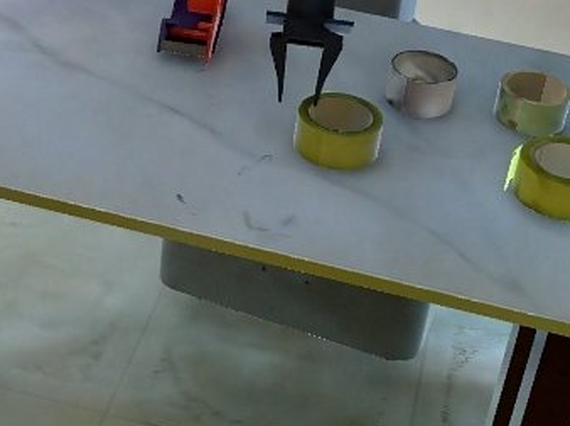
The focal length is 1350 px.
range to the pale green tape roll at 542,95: 1.77 metres
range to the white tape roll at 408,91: 1.71 metres
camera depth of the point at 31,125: 1.60 metres
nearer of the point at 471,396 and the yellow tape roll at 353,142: the yellow tape roll at 353,142
